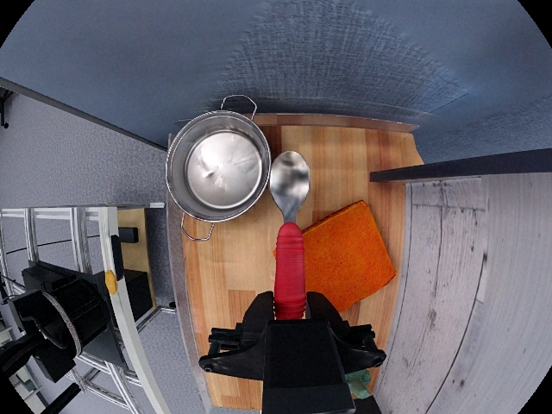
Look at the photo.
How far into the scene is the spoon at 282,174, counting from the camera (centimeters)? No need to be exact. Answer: ~17 cm
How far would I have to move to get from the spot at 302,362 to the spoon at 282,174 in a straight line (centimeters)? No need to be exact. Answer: ~13 cm
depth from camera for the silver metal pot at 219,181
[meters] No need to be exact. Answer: ~0.22 m
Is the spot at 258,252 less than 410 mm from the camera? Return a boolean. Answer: true
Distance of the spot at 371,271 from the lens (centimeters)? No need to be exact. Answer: ~21 cm
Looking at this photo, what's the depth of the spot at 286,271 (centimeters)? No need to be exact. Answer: ~15 cm
